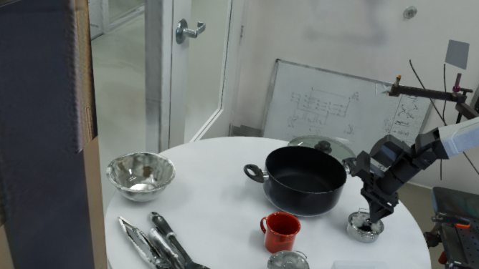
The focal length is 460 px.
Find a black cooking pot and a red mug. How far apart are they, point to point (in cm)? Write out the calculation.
Black cooking pot: pixel (287, 181), depth ~ 147.6 cm
Red mug: pixel (276, 238), depth ~ 117.5 cm
Difference across the image ~ 15.9 cm
Depth difference = 147.6 - 117.5 = 30.1 cm
Total distance = sqrt(difference across the image**2 + depth difference**2) = sqrt(15.9**2 + 30.1**2) = 34.0 cm
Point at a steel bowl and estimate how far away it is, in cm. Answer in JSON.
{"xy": [140, 166], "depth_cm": 142.0}
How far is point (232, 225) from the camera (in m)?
1.289
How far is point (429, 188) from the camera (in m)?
2.765
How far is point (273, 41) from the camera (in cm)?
262.6
